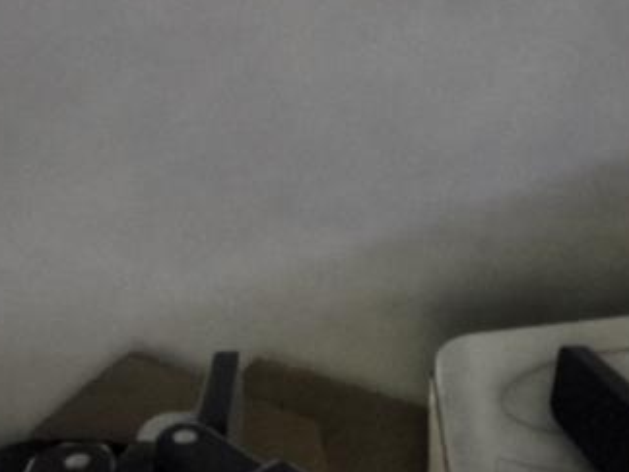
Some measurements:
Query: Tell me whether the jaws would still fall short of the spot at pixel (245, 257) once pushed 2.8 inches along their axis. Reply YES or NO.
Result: NO.
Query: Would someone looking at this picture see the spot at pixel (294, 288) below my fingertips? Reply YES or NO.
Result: NO.
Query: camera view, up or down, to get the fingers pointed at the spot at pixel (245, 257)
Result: Head up to aim at the spot at pixel (245, 257).
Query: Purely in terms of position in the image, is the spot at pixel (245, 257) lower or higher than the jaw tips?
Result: The spot at pixel (245, 257) is higher in the image.
